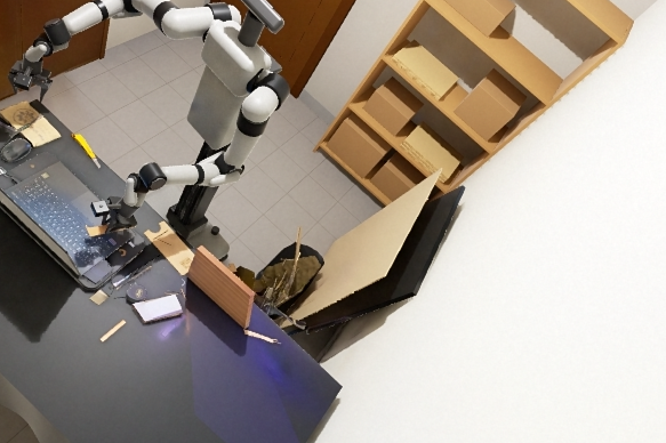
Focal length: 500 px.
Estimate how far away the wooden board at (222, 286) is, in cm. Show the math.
Physical size ~ 24.9 cm
Edges: (193, 259), (251, 312)
Apparent size = sqrt((251 - 193)**2 + (312 - 259)**2) = 79 px
Depth = focal length * physical size / apparent size = 500 * 24.9 / 79 = 157.6 cm
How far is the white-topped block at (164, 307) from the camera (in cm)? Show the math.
Physical size ~ 13.4 cm
Edges: (137, 313), (179, 304)
Apparent size = sqrt((179 - 137)**2 + (313 - 304)**2) = 43 px
Depth = focal length * physical size / apparent size = 500 * 13.4 / 43 = 155.8 cm
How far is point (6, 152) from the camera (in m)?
1.63
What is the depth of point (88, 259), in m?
1.55
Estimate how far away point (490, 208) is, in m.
1.97
